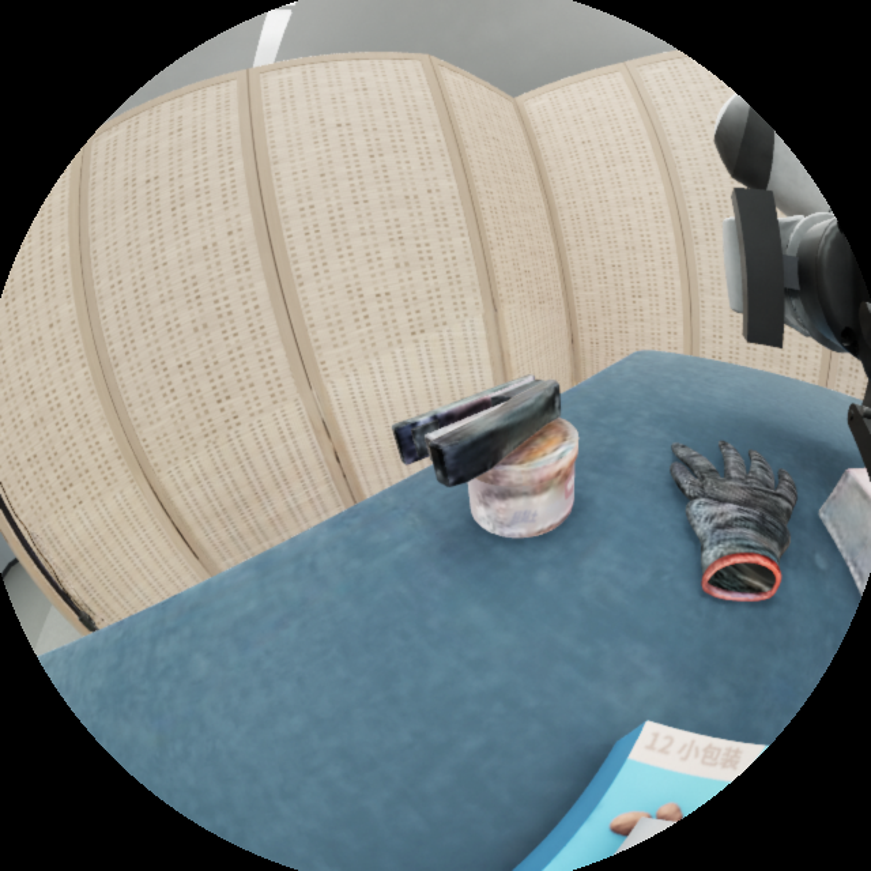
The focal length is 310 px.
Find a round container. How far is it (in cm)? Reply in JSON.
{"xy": [496, 508], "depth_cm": 20.5}
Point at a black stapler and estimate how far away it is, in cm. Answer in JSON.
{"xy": [449, 438], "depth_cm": 17.2}
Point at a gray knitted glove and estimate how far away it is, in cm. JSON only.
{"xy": [747, 528], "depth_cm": 12.3}
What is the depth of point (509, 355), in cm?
86.5
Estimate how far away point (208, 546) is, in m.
0.645
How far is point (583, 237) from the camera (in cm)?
87.8
